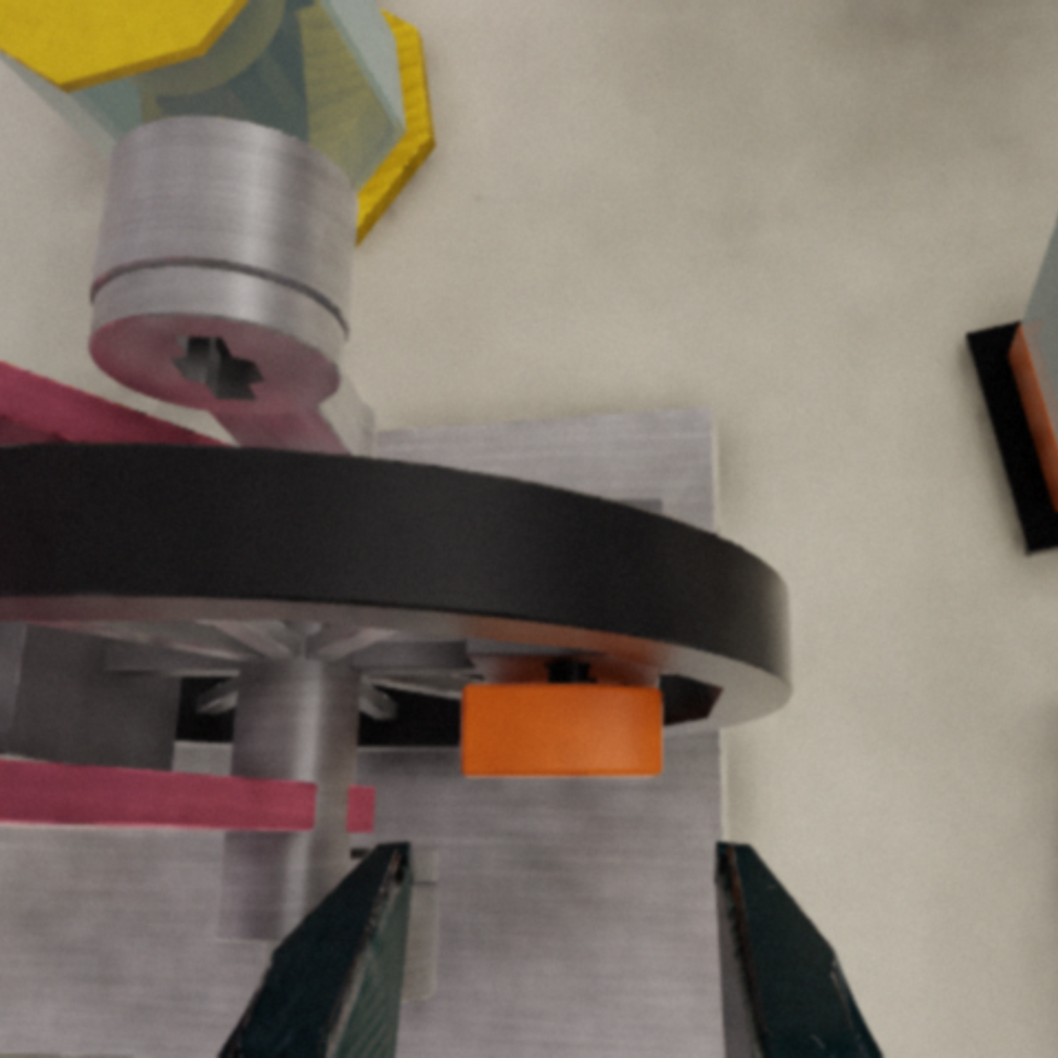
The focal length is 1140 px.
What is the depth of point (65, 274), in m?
0.287
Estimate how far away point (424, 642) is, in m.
0.152
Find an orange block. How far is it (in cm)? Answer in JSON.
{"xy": [624, 728], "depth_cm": 12.4}
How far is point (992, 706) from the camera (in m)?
0.217
